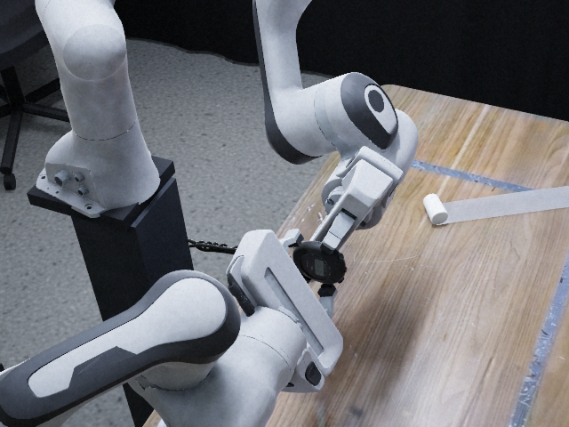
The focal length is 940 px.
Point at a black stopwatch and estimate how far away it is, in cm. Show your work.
Pixel: (310, 253)
Edges: (292, 252), (346, 270)
Apparent size = sqrt((346 - 292)^2 + (270 - 252)^2) = 57 px
True size ≈ 7.2 cm
Depth = focal length * true size / apparent size = 940 * 7.2 / 57 = 118.7 cm
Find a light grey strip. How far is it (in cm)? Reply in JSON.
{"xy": [502, 203], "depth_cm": 158.3}
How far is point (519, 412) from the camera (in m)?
1.271
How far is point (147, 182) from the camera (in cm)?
162.4
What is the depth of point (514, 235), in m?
1.525
